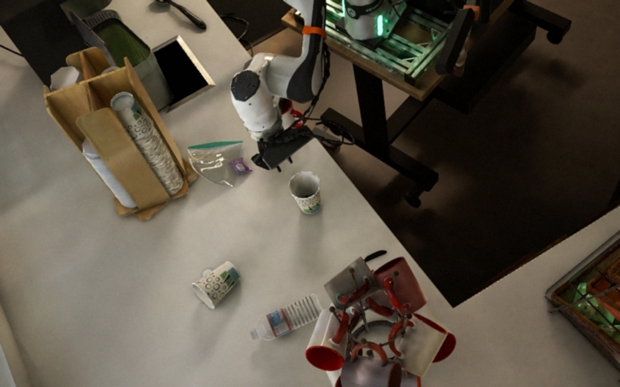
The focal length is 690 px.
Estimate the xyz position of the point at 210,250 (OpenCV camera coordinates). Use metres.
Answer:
(-0.281, 0.160, 1.951)

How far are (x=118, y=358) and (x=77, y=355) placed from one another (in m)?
0.120

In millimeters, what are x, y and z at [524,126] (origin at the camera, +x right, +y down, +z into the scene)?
(940, -296, 3026)

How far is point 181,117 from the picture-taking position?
2.216m

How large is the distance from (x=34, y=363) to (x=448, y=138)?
6.360 ft

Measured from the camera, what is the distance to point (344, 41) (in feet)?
7.482

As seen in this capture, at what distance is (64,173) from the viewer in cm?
216.9

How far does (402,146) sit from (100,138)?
162.9 cm

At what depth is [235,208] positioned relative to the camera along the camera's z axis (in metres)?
2.009

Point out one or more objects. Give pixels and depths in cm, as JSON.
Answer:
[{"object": "cup", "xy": [214, 285], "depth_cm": 181.2}, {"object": "clear plastic water bottle", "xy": [294, 312], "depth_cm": 175.0}, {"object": "mug tree", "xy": [382, 292], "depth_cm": 162.1}, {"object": "clear plastic bag", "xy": [210, 162], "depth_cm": 205.6}]

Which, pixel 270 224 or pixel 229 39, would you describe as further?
pixel 229 39

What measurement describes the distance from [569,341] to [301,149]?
91.4 cm

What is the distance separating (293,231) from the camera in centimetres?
194.2

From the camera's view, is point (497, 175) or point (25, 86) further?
point (497, 175)

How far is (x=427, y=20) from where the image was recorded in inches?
88.99

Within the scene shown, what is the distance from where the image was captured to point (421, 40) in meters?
2.274

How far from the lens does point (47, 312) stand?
1.926 m

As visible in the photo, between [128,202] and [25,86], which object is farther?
[25,86]
